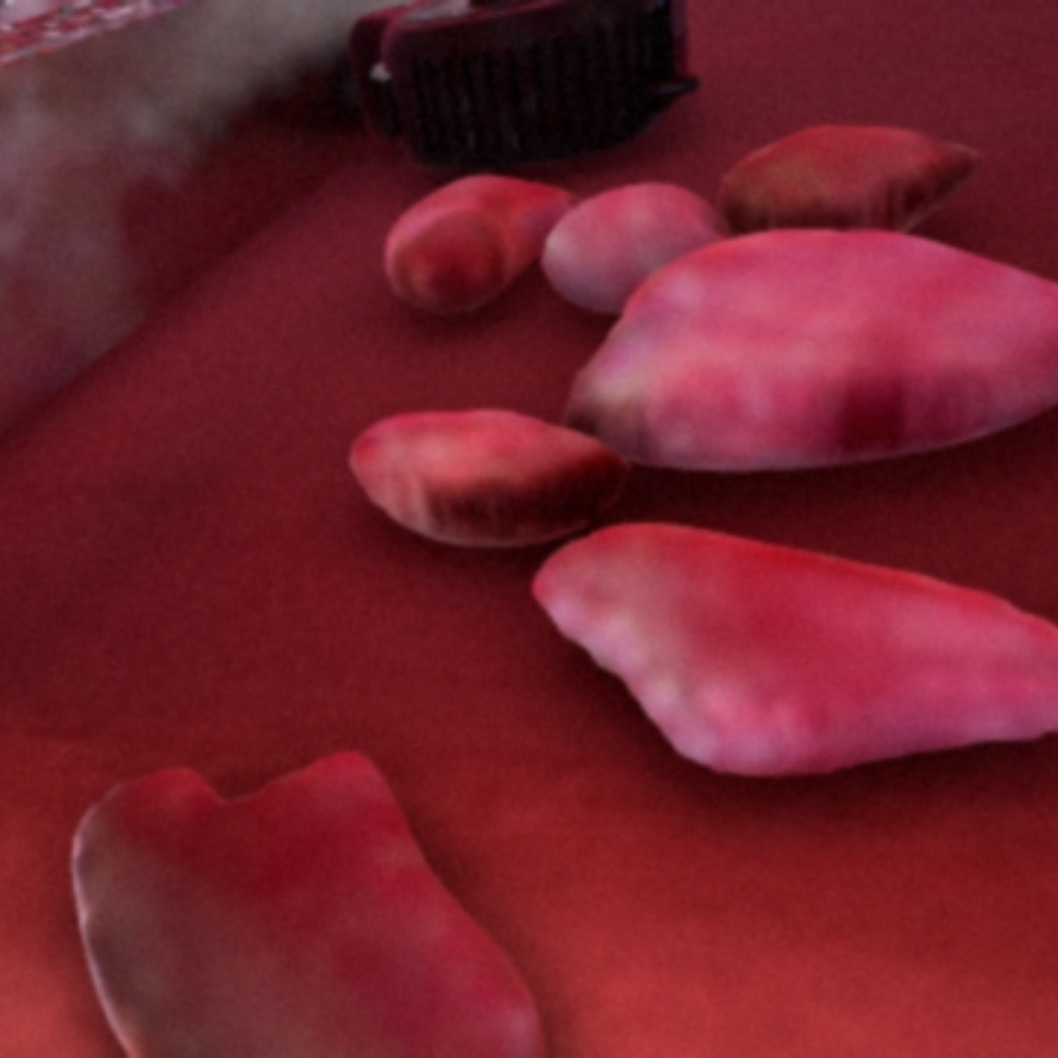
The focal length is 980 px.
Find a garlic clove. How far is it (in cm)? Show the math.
Pixel: (665, 595)
Opposite edges: (808, 772), (852, 561)
Apparent size = √((852 - 808)² + (772 - 561)²) = 216 px
Physical size ≈ 1.4 cm
Depth = focal length × physical size / apparent size = 980 × 1.4 / 216 = 6.4 cm
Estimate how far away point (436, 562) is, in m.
0.096
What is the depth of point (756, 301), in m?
0.090
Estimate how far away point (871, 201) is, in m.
0.126
